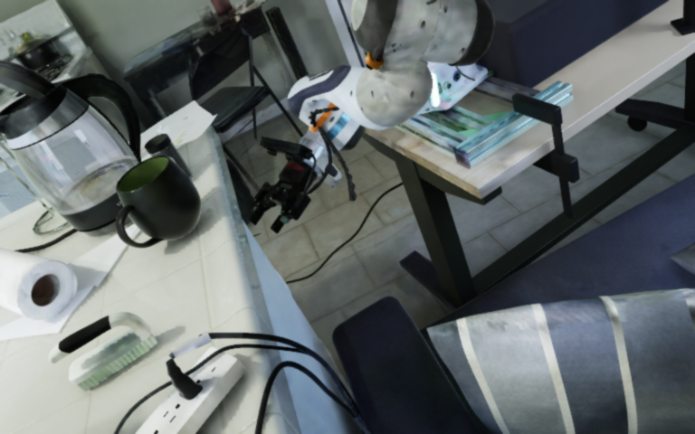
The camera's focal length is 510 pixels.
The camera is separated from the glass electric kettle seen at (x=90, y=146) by 81.6cm.
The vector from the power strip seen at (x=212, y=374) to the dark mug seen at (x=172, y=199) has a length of 31.4cm.
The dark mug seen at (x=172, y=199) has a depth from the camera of 73.9cm.
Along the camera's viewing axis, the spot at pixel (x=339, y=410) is 93.6cm out.
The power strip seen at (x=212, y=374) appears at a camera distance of 51.3cm.
